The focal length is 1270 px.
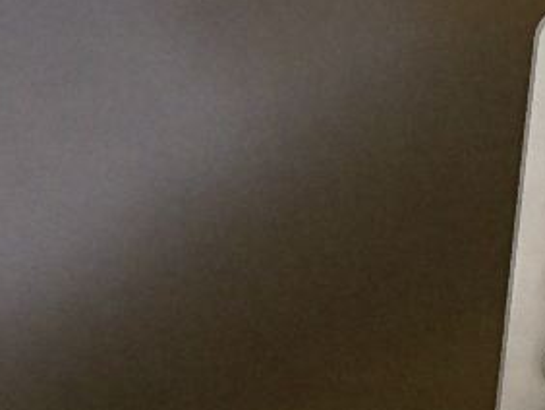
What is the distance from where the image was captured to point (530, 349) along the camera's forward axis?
191 millimetres

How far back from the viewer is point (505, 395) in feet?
0.63

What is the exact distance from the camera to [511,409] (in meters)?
0.19

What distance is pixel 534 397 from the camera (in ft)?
0.63

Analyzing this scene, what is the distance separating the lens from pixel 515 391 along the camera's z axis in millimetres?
192

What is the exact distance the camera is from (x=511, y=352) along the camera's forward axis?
19.1 cm

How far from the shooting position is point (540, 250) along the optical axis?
189mm
